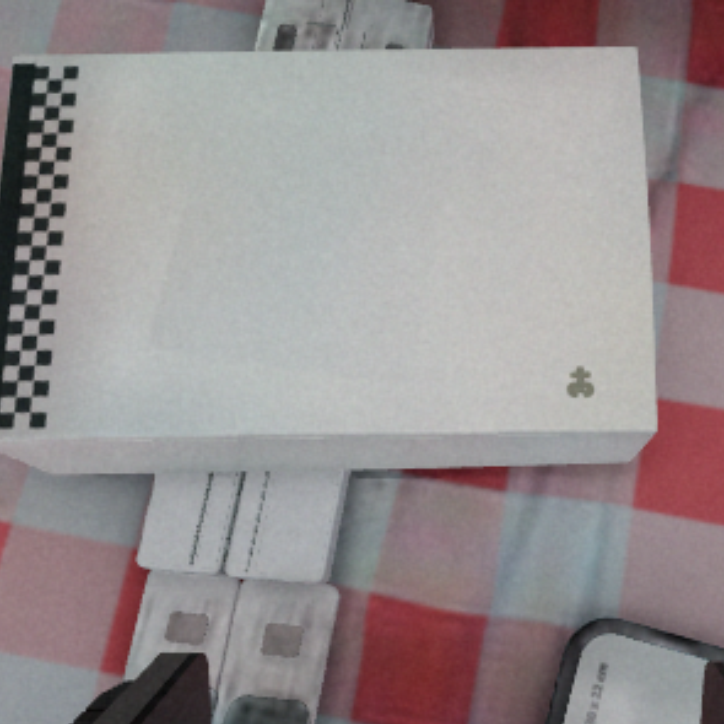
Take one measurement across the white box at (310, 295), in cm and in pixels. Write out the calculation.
True span ≈ 12.4 cm
Edge pixels: (307, 51), (313, 470)
Span in the image = √((313 − 307)² + (470 − 51)²) = 419 px
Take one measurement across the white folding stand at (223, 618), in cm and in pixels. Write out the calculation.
True span ≈ 6.3 cm
Edge pixels: (140, 609), (333, 631)
Span in the image = √((333 − 140)² + (631 − 609)²) = 194 px
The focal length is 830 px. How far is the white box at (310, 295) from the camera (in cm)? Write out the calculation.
Depth = focal length × true span / span in the image = 830 × 12.4 / 419 = 24.6 cm
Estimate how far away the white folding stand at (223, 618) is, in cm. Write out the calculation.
Depth = focal length × true span / span in the image = 830 × 6.3 / 194 = 27.0 cm
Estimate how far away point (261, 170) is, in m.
0.24
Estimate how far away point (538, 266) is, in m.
0.23
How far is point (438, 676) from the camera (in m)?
0.27
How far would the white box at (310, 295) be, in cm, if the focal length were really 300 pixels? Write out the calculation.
Depth = focal length × true span / span in the image = 300 × 12.4 / 419 = 8.9 cm
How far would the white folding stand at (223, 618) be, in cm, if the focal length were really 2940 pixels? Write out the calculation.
Depth = focal length × true span / span in the image = 2940 × 6.3 / 194 = 95.5 cm
